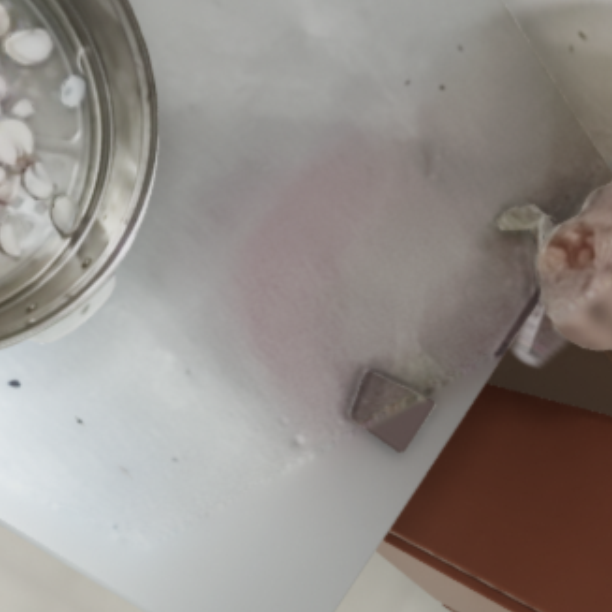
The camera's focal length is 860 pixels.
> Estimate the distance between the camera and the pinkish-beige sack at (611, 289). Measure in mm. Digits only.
817
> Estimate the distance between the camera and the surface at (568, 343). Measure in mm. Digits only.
956
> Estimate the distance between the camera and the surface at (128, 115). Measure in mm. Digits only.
567
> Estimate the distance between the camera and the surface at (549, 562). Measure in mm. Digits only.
997
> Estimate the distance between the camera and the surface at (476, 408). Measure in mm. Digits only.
1249
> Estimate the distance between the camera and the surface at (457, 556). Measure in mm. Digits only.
1092
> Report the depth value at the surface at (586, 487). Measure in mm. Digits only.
1032
